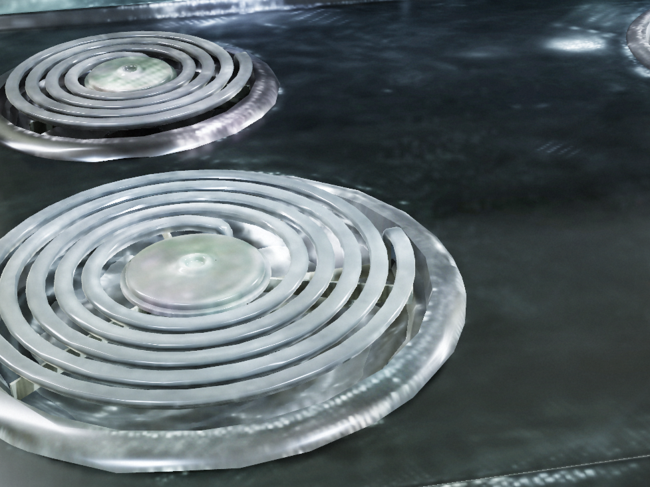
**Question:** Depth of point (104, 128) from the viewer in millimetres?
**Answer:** 611

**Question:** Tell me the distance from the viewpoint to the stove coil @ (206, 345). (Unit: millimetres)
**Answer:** 426

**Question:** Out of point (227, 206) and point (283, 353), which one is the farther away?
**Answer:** point (227, 206)

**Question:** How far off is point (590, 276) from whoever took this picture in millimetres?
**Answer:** 484

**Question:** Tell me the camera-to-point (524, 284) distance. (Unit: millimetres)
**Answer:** 480

